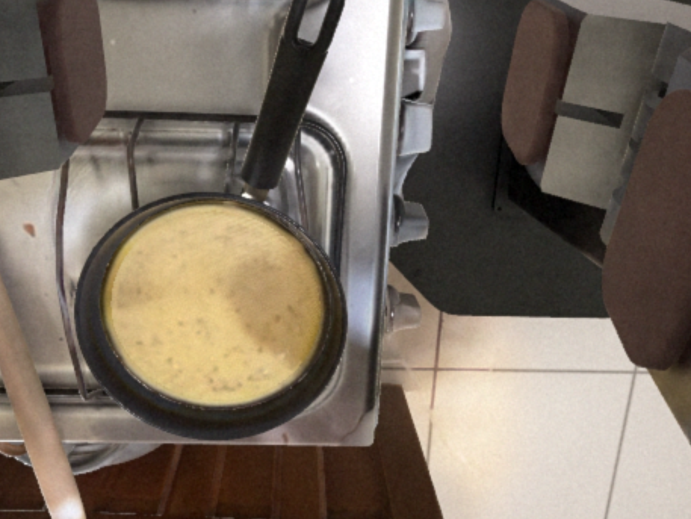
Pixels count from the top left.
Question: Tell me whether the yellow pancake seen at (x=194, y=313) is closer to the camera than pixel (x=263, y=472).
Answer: yes

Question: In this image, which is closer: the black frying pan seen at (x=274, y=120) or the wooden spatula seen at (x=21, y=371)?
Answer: the black frying pan

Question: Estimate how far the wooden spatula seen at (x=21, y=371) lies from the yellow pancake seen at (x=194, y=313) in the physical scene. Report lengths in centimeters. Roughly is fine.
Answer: ~13 cm

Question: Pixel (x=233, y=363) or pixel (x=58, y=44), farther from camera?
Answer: pixel (x=233, y=363)

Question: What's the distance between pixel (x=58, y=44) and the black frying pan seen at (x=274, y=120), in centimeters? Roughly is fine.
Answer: ~15 cm

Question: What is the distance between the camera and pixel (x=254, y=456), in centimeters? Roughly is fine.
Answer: ~106 cm

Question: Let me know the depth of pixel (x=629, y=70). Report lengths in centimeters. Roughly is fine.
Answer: ~10 cm

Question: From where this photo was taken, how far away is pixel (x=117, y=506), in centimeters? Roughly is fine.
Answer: ~92 cm

